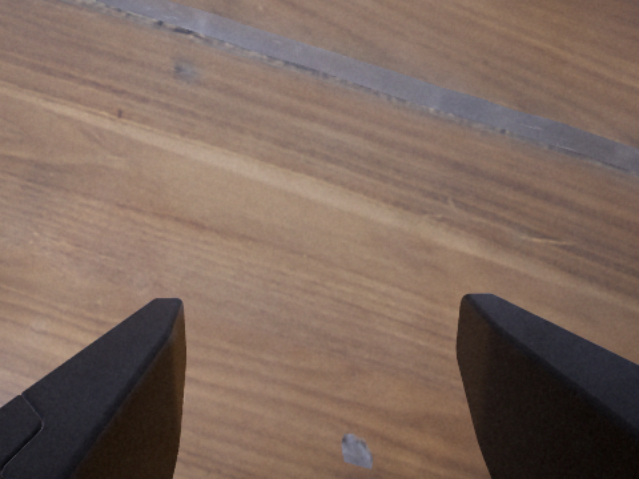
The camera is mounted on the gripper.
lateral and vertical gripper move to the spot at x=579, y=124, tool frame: 18.3 centimeters to the right, 6.0 centimeters down
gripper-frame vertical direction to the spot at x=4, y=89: down
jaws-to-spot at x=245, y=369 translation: 1.5 centimeters to the left, 15.3 centimeters down, 22.3 centimeters forward
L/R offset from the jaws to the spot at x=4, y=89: 14.9 centimeters to the left
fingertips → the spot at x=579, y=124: 39.7 centimeters
